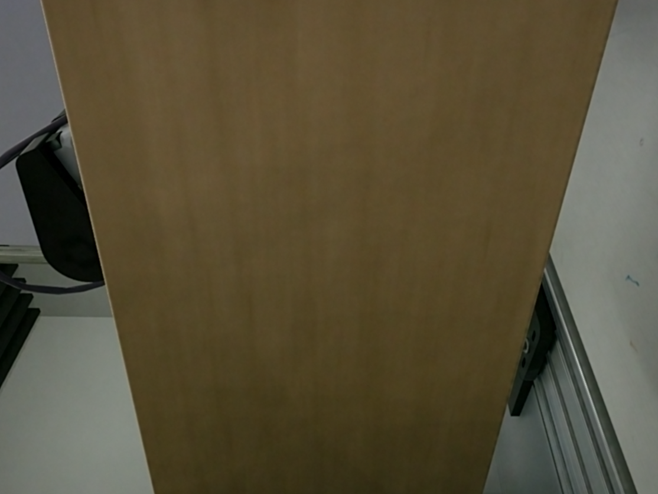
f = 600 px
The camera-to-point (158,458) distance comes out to 0.09 meters.
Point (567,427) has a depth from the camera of 0.43 meters.
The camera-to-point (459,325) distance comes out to 0.07 meters.
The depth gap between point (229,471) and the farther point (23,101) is 0.72 meters.
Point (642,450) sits 0.33 meters from the camera.
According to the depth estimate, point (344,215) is 0.06 meters from the camera.
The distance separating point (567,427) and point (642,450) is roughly 0.10 meters.
